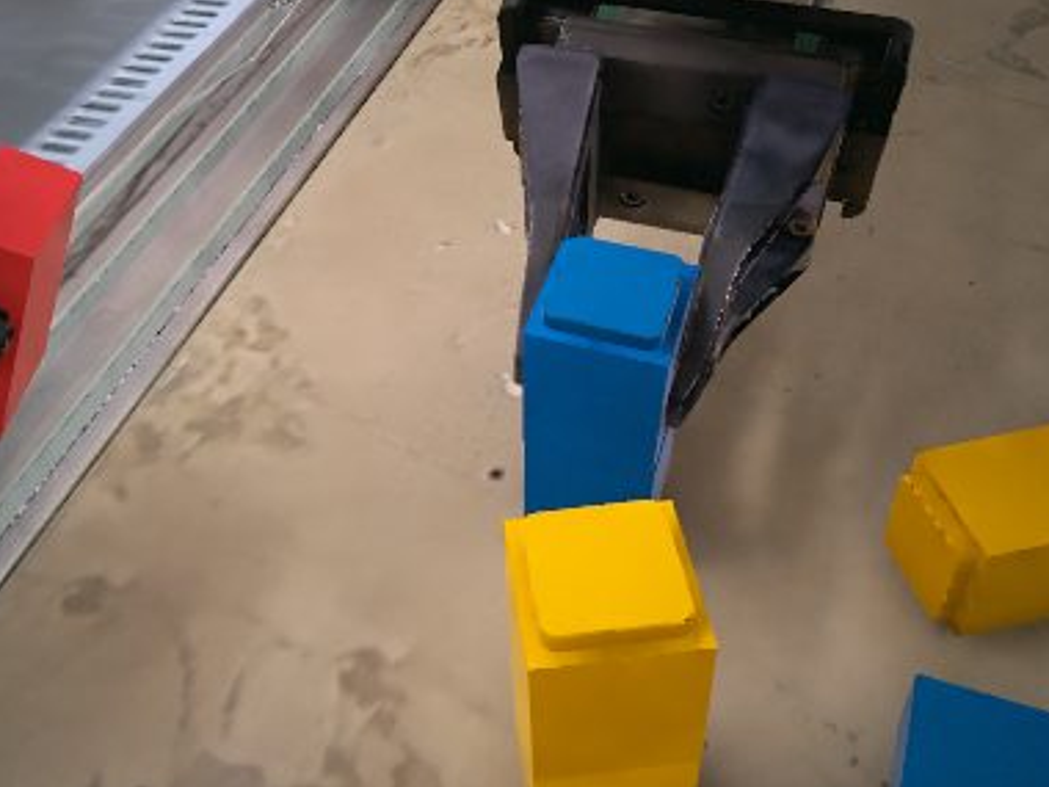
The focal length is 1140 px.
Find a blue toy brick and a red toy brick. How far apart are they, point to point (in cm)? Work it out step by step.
Blue toy brick: pixel (583, 393), depth ≈ 25.7 cm
Red toy brick: pixel (9, 197), depth ≈ 25.1 cm
Offset across the image ≈ 13.4 cm
Depth offset = 25.7 - 25.1 = 0.6 cm
Straight-line distance = sqrt(offset across the image^2 + depth offset^2) = sqrt(13.4^2 + 0.6^2) = 13.4 cm
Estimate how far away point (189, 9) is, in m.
0.56
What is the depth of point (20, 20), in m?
0.57
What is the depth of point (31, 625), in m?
0.30
